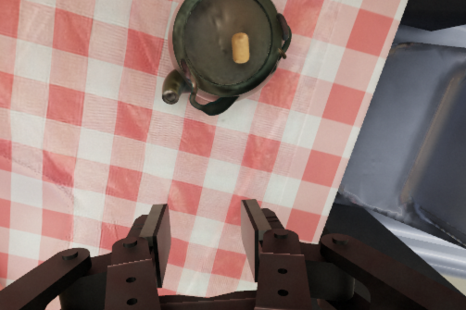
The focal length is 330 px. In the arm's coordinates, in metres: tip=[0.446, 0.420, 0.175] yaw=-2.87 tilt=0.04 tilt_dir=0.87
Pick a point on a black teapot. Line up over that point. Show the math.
Black teapot: at (196, 85)
Where the gripper would land: (207, 150)
Gap right in the picture ≈ -0.004 m
Gap up in the picture ≈ 0.059 m
Picture right, in the arm's axes = (cos(yaw), sin(yaw)) = (cos(-2.87), sin(-2.87)) = (-0.963, -0.268)
Picture up, in the arm's axes = (-sin(yaw), cos(yaw)) = (0.268, -0.963)
Move = gap right * picture right + gap up * picture up = -0.004 * (-0.963, -0.268) + 0.059 * (0.268, -0.963) = (0.020, -0.056) m
Goal = tip + move = (0.446, 0.420) + (0.020, -0.056) = (0.466, 0.364) m
Length of the move = sqrt(0.020^2 + (-0.056)^2) = 0.059 m
Lined up to begin with (within 0.02 m)? 0.059 >= 0.02, so no
